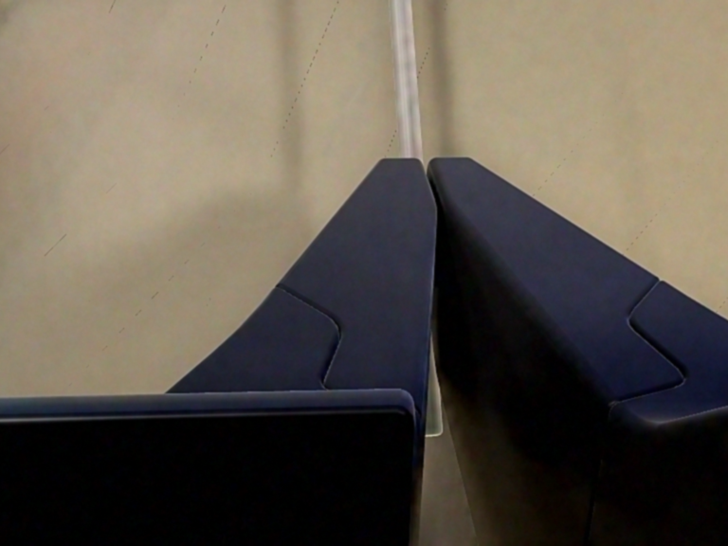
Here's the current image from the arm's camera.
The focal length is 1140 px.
distance the surface at (376, 21) and the surface at (176, 247) Answer: 1.6 in
distance the surface at (581, 15) and the surface at (386, 179) Answer: 2.6 in
distance the surface at (150, 355) and the surface at (188, 280) Answer: 0.4 in
How much distance separates the camera from the surface at (376, 21)? Answer: 6.0 in
